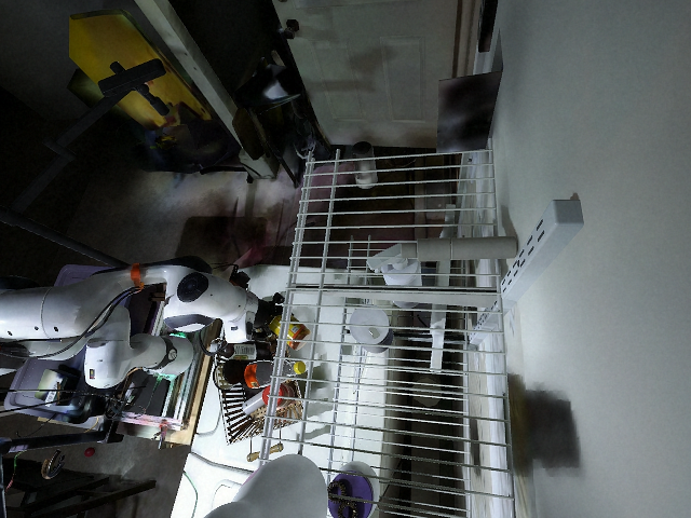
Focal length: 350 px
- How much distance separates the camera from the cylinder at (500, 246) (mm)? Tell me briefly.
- It's about 450 millimetres away.
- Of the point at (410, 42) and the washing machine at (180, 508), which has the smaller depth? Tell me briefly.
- The washing machine at (180, 508), it seems.
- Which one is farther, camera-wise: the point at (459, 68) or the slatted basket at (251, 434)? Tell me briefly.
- It's the point at (459, 68).
